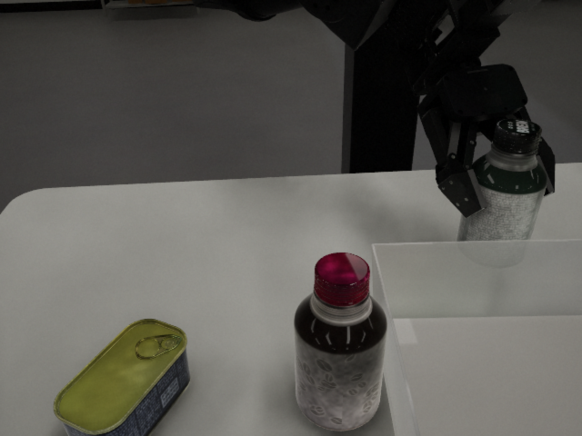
Which one is closer to the lens, the bottle at (332, 395) or the spot at pixel (488, 81), in this image? Reply in plain English.
The bottle at (332, 395), it seems.

What's the length of the vector from the spot at pixel (279, 178) to the bottle at (332, 395) (m)? Reply in plain English.
Close to 0.411 meters.

What's the camera depth reading for the spot at pixel (19, 345) (m)? Reply in plain English.
Depth: 0.466 meters.

